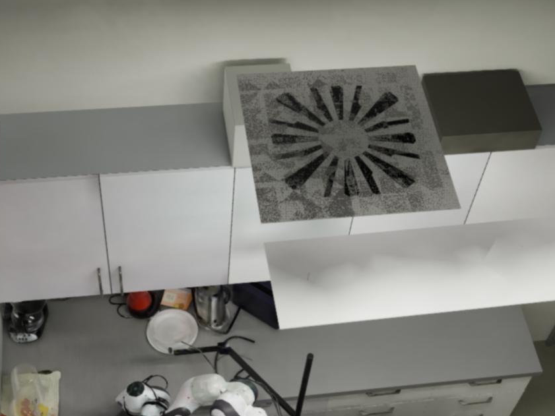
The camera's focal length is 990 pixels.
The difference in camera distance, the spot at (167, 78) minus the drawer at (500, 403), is -125 centimetres.
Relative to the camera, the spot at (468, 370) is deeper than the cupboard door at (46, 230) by 87 centimetres.
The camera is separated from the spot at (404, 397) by 467 centimetres.
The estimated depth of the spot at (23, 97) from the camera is 361 centimetres.
